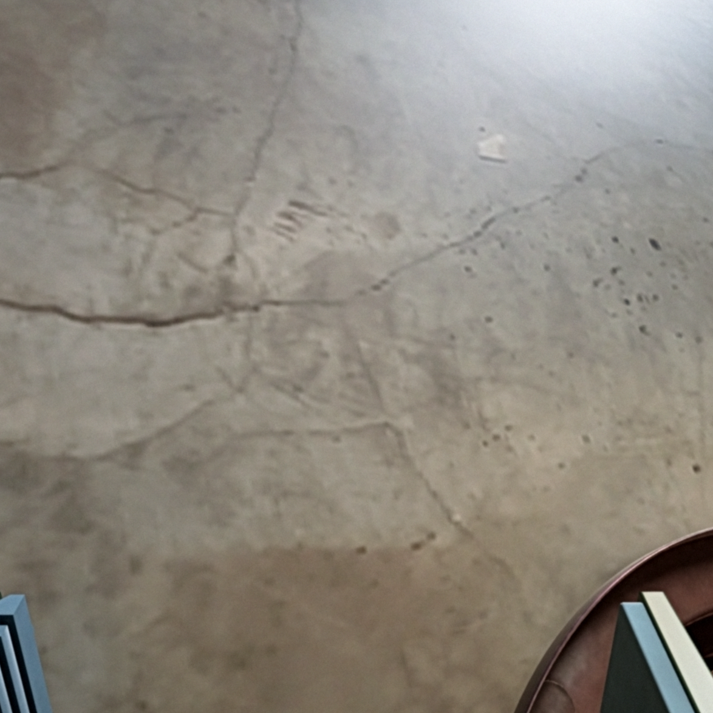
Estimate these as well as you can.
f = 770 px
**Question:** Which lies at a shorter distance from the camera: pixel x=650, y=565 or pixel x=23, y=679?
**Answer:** Pixel x=23, y=679.

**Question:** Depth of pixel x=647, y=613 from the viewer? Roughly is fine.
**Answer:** 11 cm.

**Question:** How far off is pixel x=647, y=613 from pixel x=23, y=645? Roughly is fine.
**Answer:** 9 cm.

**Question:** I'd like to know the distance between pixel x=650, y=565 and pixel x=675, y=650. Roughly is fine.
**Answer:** 9 cm.

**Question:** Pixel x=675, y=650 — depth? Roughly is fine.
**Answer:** 10 cm.

